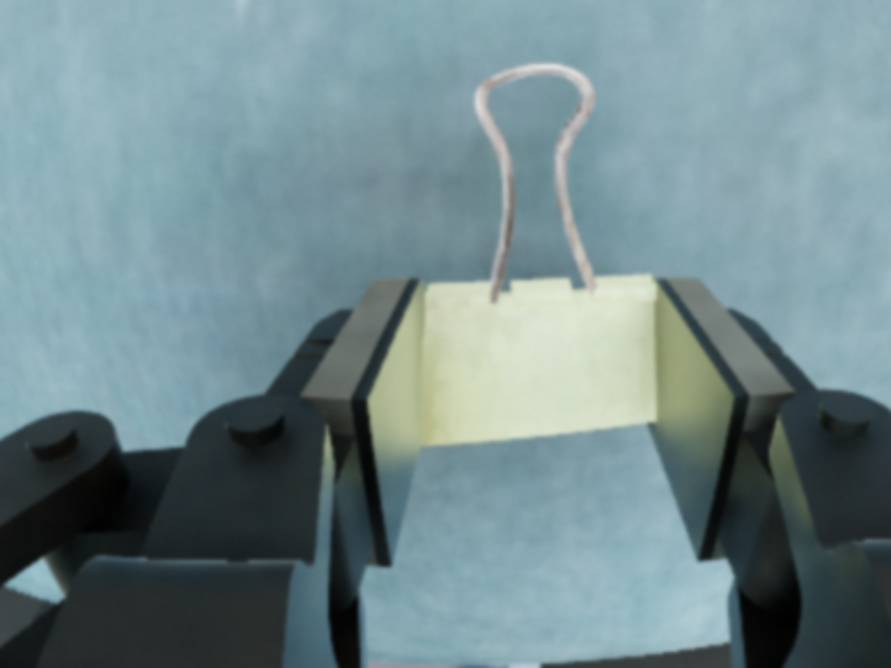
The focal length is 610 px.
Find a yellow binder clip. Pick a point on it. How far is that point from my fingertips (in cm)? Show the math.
Where the fingertips would meet: pixel (537, 357), depth ≈ 8.5 cm
Yellow binder clip: pixel (474, 395), depth ≈ 8.4 cm
Forward = object depth − fingertip depth = 8.4 − 8.5 = -0.1 cm
Right of the fingertips ≈ -0.9 cm
Down from the fingertips ≈ 0.5 cm
Total distance = √(forward² + right² + down²) = √((-0.1)² + (-0.9)² + 0.5²) = 1.0 cm
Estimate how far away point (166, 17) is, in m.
0.129
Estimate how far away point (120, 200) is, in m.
0.143
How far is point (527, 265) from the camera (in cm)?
14.9
